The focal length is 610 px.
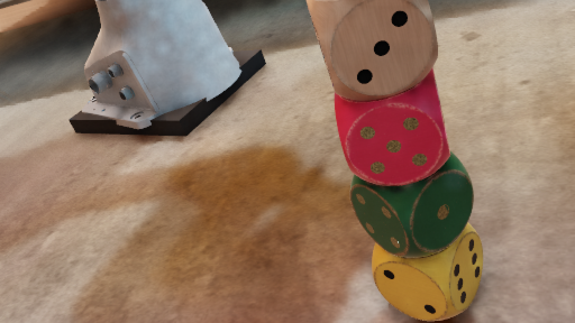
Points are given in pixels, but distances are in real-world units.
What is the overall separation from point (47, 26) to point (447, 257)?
1381mm

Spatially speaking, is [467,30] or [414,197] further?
[467,30]

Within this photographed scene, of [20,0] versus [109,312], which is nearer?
[109,312]

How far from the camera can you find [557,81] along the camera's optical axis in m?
0.530

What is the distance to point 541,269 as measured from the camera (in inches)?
14.20

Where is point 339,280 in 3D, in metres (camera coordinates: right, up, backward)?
(0.035, -0.080, -0.408)

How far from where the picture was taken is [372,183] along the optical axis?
315 mm

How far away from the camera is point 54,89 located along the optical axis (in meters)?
1.005

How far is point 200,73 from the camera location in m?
0.693

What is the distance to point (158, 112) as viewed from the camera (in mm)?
695

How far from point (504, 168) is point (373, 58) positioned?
0.227m

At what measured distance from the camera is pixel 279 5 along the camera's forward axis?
99.8 centimetres

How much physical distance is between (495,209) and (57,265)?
372mm

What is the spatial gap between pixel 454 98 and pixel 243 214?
0.224m

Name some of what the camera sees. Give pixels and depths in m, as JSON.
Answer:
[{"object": "yellow die", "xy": [398, 283], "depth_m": 0.347}, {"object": "green die", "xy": [393, 212], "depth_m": 0.308}, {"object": "red die", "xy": [372, 137], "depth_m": 0.290}]

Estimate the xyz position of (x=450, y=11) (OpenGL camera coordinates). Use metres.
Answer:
(0.199, 0.183, -0.740)

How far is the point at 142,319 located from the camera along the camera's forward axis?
44.0cm

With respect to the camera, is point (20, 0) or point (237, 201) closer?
point (237, 201)
